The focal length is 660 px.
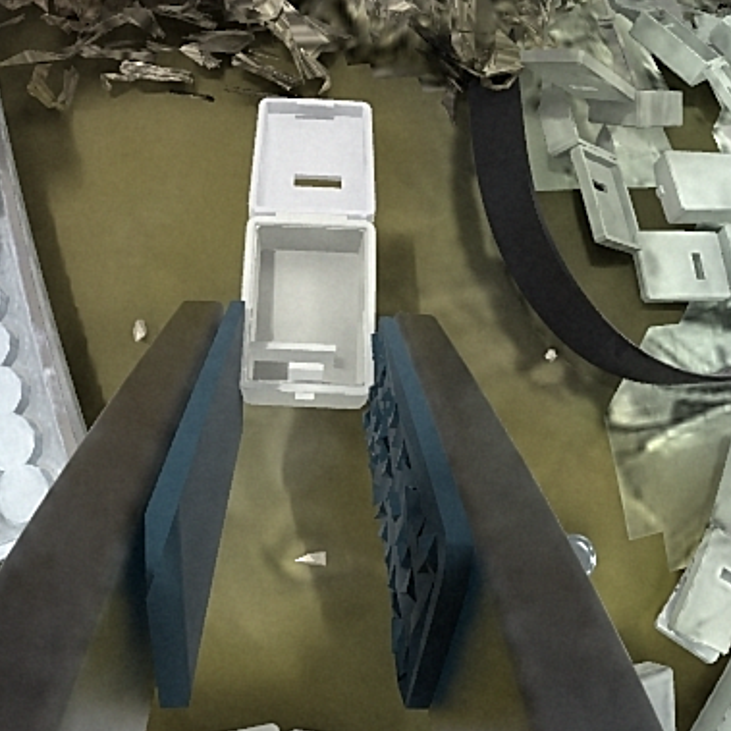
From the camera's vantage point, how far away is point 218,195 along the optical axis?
6.17 inches

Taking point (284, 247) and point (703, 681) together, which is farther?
point (703, 681)

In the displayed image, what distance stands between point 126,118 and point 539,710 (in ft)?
0.562

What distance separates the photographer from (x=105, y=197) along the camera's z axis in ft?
0.504

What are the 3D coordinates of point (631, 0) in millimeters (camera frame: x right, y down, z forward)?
(87, -120, 182)

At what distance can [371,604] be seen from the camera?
135mm

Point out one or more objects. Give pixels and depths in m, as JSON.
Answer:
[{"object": "white plastic case", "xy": [299, 292], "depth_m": 0.102}, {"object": "black strap", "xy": [521, 236], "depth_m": 0.146}]

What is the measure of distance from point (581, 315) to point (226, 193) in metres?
0.087

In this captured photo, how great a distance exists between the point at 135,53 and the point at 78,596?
16.9cm

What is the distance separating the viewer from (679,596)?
13.3cm

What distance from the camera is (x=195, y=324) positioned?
0.260 ft

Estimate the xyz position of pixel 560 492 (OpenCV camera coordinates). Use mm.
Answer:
(45, 28, 146)

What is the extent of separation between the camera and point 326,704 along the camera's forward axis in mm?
128

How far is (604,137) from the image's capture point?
0.165 m

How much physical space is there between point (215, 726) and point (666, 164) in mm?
180

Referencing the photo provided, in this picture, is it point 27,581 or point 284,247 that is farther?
point 284,247

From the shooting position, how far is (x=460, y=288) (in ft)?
0.514

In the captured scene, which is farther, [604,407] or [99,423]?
[604,407]
